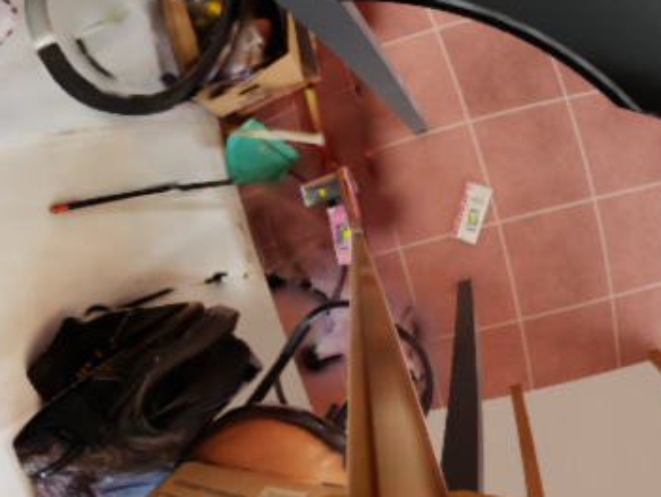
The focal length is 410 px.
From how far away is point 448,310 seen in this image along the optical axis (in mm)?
1238

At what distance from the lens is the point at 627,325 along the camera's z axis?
1.058 m

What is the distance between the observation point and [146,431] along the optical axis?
18.97 inches

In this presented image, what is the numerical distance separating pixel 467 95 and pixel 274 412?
1.006 m

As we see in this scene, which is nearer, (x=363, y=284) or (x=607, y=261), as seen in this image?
(x=363, y=284)

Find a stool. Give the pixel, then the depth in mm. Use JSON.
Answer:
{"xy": [303, 448], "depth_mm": 581}

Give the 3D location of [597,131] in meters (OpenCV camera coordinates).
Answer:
(0.777, -0.367, 1.016)

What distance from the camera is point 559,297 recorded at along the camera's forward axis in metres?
1.122

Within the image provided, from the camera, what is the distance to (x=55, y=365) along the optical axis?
584 millimetres

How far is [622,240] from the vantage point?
3.398ft

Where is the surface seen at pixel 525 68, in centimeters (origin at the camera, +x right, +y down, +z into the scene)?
(56.4, -54.5, 105.7)

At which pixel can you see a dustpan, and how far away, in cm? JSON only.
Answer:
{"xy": [269, 159], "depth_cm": 129.5}

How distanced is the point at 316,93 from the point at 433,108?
37.0 cm

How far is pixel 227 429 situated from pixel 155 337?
0.209m

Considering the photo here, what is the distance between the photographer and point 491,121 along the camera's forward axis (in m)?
1.115

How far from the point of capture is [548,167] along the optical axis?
1082 millimetres

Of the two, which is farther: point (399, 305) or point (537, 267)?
point (399, 305)

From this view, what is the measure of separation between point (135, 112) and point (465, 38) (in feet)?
3.061

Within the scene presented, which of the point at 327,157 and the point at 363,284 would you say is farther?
the point at 327,157
